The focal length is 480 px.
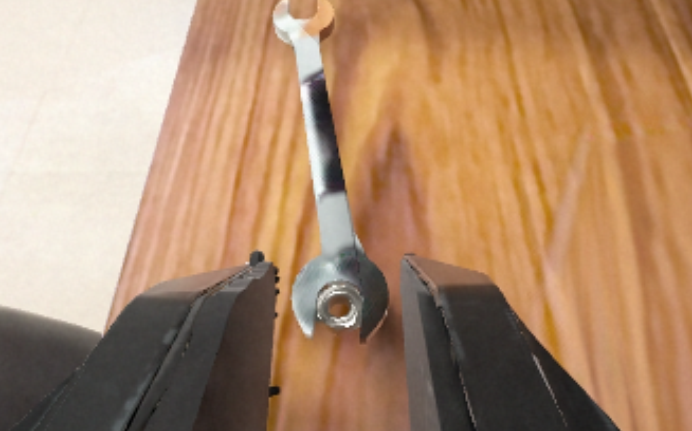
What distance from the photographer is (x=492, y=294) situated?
0.046m

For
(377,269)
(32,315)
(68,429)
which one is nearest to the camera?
(68,429)

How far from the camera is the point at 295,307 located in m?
0.092

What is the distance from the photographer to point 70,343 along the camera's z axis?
241 mm

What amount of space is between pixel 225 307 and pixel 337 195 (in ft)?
0.198

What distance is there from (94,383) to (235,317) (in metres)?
0.014

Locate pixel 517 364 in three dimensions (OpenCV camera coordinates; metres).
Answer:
(0.014, 0.012, 0.037)

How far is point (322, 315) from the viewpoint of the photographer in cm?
9.0

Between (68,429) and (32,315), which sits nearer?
(68,429)

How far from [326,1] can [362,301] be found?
89 millimetres

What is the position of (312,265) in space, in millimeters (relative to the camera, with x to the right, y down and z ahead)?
(-7, 10, 96)

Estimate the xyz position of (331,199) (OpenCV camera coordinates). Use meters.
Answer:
(-0.003, -0.003, 0.105)

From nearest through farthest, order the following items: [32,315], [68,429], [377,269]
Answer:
[68,429], [377,269], [32,315]

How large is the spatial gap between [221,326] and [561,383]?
32 millimetres

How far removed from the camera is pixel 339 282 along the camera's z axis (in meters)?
0.095

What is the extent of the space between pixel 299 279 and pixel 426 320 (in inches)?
2.10

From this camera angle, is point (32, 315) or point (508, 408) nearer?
point (508, 408)

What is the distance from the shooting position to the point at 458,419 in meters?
0.034

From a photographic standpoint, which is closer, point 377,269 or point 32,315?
point 377,269

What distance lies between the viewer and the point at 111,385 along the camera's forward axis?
0.121 ft

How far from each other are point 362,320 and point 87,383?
5.8cm

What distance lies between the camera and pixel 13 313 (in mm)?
231

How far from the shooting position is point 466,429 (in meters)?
0.033
